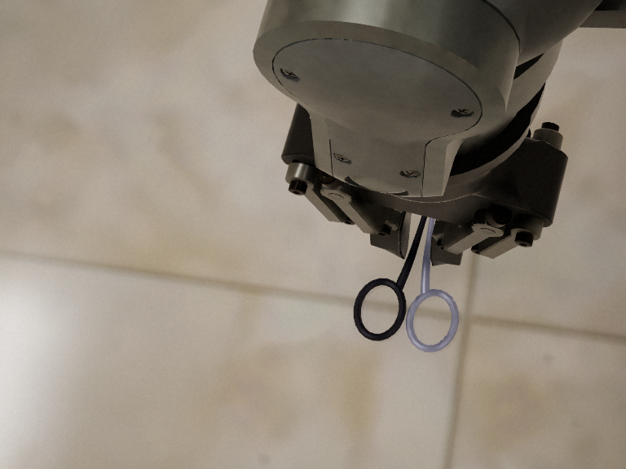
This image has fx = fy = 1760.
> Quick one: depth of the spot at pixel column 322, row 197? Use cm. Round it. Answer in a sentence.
The camera is 60 cm from the spot at pixel column 322, row 197.
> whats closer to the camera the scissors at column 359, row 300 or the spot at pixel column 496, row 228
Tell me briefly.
Looks like the spot at pixel column 496, row 228.
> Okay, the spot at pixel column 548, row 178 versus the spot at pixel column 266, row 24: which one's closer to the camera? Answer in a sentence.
The nearer one is the spot at pixel column 266, row 24.
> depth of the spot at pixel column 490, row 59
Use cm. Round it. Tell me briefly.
Roughly 37 cm from the viewpoint.
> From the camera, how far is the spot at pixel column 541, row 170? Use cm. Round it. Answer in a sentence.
The depth is 58 cm.
